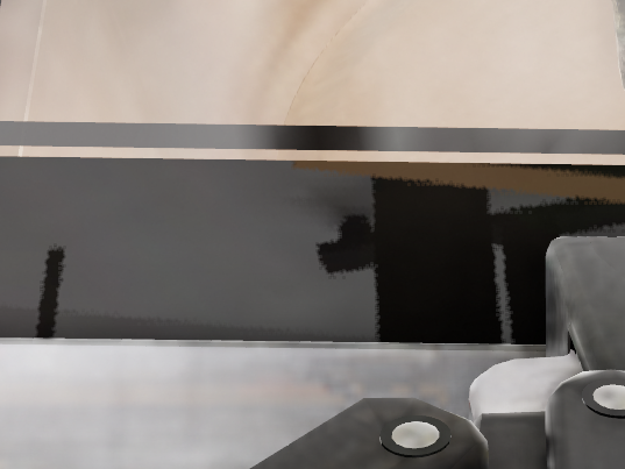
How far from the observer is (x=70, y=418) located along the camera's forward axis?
171 mm

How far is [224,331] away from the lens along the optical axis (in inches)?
7.13

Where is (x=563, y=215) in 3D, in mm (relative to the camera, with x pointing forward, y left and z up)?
(193, -34, 3)

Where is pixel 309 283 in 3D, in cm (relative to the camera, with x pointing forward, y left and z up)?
(18.6, 0.0, -0.6)

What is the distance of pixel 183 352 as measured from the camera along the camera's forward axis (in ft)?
0.58

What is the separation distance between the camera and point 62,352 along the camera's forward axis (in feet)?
0.58

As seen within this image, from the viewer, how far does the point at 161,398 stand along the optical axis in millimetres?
173

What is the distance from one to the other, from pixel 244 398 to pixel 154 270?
0.92 inches

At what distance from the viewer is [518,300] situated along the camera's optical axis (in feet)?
0.61

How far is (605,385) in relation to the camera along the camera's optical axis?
0.13 meters

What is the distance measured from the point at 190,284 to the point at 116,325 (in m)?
0.01

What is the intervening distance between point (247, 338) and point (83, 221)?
29mm

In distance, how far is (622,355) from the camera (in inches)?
5.46

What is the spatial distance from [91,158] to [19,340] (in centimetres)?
3.1

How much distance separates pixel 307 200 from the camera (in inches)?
7.61

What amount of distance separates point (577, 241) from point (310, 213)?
1.64 inches

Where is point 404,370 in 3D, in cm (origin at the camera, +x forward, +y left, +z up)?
(17.6, -1.1, -1.7)
